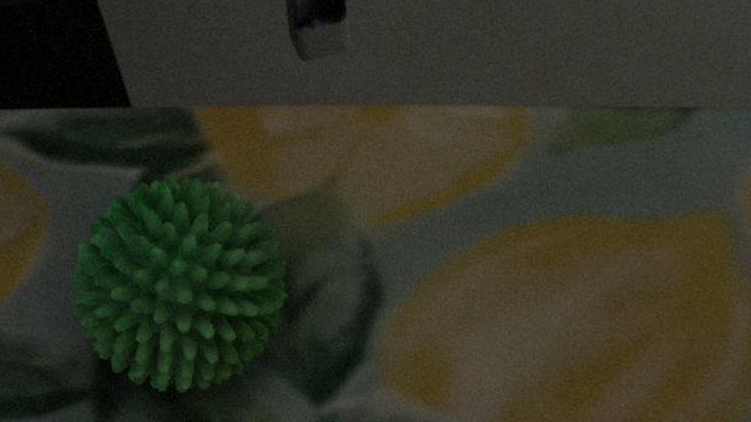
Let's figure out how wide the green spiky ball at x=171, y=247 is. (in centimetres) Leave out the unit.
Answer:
3.6
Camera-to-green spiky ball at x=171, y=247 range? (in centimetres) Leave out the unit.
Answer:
29.1
